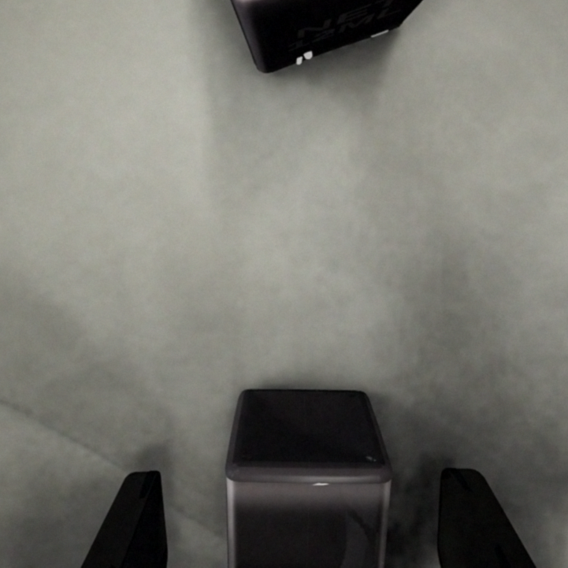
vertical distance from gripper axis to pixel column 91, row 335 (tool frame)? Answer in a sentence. Nudge it 3.3 cm up.
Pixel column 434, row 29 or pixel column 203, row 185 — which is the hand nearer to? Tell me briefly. closer: pixel column 203, row 185
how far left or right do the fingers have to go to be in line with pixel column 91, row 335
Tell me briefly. Estimate: 4.4 cm left.
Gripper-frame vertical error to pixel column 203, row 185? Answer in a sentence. The gripper should go 6.4 cm up.
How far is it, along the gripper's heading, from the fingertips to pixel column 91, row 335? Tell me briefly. Around 1.0 cm forward.
